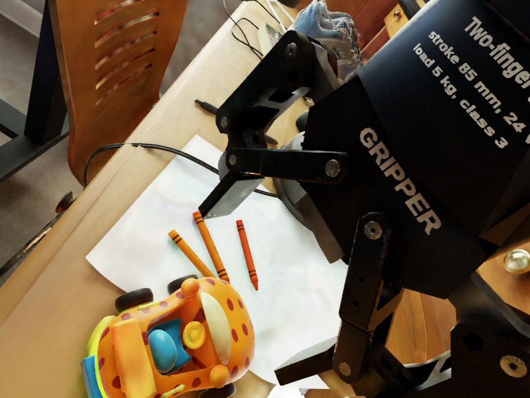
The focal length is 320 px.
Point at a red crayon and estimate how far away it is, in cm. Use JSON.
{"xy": [248, 262], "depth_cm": 34.4}
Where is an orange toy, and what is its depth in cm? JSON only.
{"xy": [189, 336], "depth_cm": 22.9}
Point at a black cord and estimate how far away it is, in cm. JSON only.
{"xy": [172, 150], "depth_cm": 36.4}
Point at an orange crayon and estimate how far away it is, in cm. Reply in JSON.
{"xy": [199, 266], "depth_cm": 30.6}
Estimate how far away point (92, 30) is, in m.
0.496
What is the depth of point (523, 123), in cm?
6.5
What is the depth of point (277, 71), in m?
0.131
